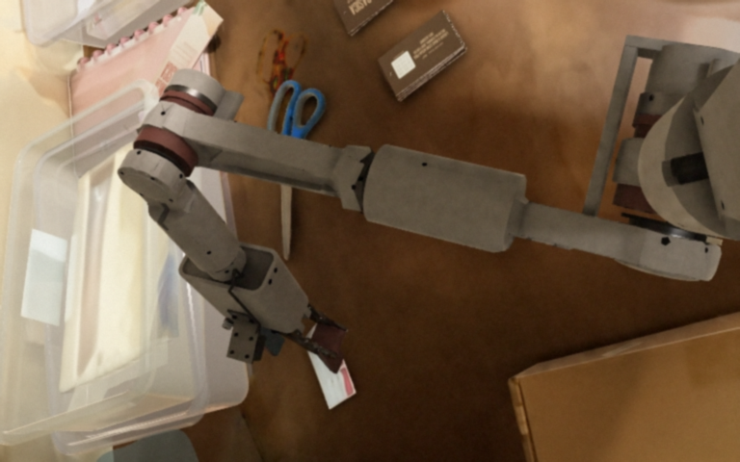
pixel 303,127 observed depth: 94.1cm
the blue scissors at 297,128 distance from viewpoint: 94.5cm
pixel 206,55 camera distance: 102.7cm
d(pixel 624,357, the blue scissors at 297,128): 45.2cm
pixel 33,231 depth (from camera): 97.2cm
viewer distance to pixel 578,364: 69.0cm
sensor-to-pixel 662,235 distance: 47.8cm
